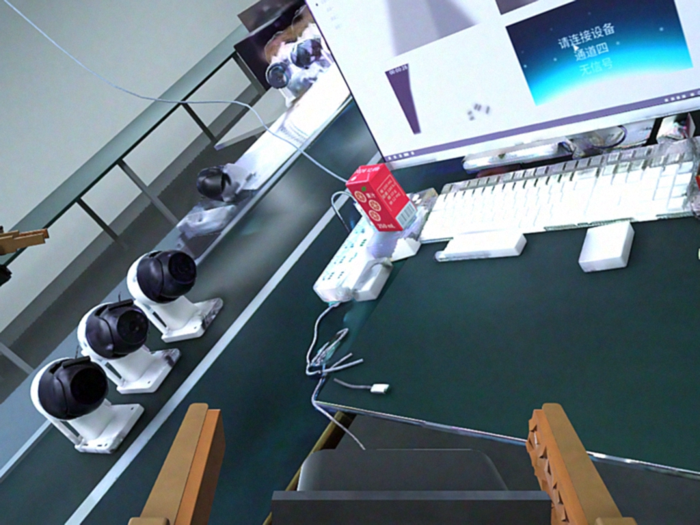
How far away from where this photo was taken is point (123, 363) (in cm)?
133.0

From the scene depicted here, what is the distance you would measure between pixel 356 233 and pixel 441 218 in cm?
19.1

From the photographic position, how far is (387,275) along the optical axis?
1082mm

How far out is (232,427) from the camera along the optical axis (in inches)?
40.37

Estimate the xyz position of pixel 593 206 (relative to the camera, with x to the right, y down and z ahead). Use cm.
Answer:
(32.8, -7.5, 86.3)

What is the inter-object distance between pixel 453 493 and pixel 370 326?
931 mm

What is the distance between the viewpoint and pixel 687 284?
27.11 inches

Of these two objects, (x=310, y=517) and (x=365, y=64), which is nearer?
(x=310, y=517)

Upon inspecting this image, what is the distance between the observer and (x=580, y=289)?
0.780 metres

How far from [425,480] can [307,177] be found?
5.580 ft

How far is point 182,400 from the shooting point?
47.06 inches

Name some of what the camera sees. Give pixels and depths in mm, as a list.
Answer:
- white rectangular block (516, 243): 896 mm
- red drink carton (394, 216): 1065 mm

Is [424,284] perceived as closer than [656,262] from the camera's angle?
No

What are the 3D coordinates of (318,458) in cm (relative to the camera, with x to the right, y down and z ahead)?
(-0.4, 2.3, 7.6)

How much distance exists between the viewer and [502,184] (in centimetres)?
102.9

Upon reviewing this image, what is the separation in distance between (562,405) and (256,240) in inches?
42.24

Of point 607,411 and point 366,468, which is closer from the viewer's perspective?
point 366,468

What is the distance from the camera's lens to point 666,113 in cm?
73.5
